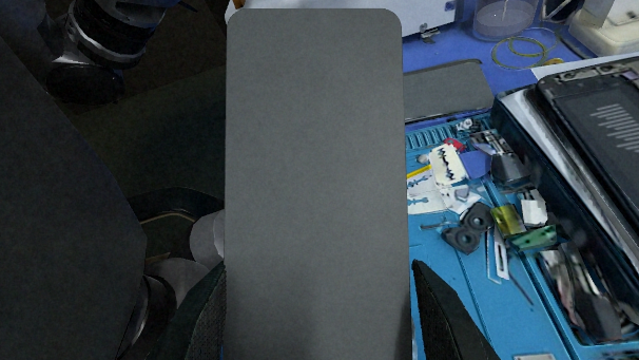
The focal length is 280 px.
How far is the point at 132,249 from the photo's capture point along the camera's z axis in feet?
0.717

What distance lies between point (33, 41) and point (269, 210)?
0.940ft

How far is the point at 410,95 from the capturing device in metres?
0.295

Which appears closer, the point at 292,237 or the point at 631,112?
the point at 292,237

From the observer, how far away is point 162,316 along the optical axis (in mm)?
258

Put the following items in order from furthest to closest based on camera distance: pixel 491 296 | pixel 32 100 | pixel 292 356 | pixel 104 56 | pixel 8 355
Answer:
pixel 104 56 > pixel 491 296 > pixel 32 100 > pixel 8 355 > pixel 292 356

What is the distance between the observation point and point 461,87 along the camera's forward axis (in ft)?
0.922

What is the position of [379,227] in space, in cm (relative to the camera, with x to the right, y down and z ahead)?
(2.3, 1.8, 10.8)

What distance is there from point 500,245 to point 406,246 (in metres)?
0.124

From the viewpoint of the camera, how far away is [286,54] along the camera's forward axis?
113 mm

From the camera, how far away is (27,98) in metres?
0.149

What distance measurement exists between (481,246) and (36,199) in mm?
261

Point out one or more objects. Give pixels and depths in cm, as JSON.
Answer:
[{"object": "razor blade", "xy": [442, 163], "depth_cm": 23.7}, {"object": "screen", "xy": [284, 94], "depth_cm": 11.2}]

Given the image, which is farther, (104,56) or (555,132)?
(104,56)

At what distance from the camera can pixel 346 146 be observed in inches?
4.34

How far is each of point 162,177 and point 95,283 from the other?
163.0 centimetres

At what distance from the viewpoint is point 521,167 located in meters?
0.206

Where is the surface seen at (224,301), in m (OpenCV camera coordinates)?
(-0.034, 0.044, 0.102)
